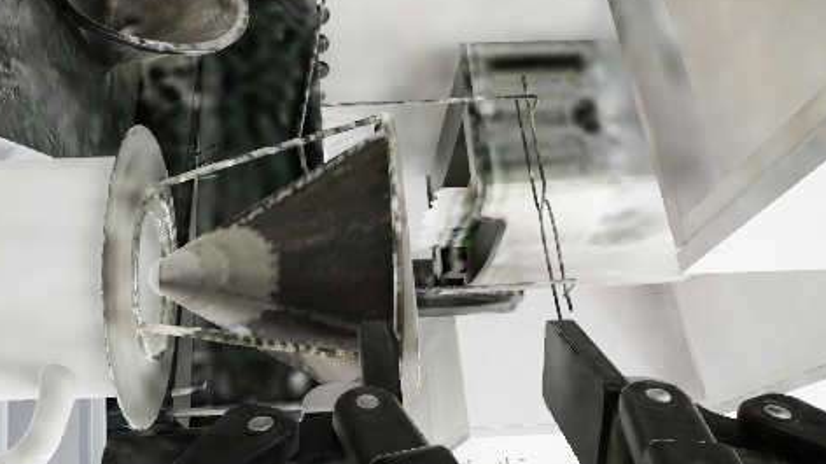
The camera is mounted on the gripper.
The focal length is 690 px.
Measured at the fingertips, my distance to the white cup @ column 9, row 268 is 4.9 inches.
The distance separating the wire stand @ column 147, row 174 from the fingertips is 4.9 inches.
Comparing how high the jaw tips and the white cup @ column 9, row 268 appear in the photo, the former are lower.
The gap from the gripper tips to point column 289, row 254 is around 2.5 inches.
